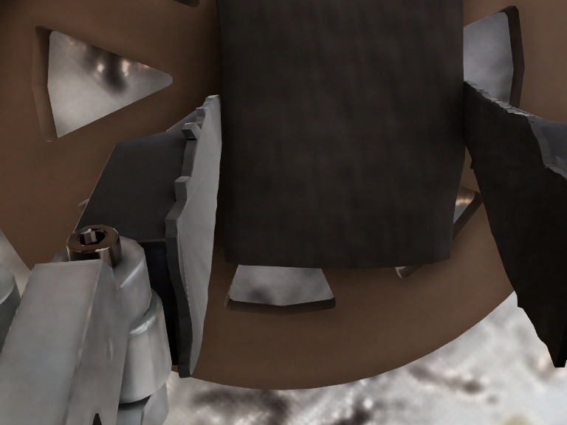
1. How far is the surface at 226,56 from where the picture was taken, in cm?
12.2
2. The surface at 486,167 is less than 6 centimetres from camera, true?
No.
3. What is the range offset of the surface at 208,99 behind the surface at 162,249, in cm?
4.2
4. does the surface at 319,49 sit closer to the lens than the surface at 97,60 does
Yes.
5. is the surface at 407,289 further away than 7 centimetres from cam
Yes.
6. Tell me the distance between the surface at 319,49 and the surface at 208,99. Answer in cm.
2.2
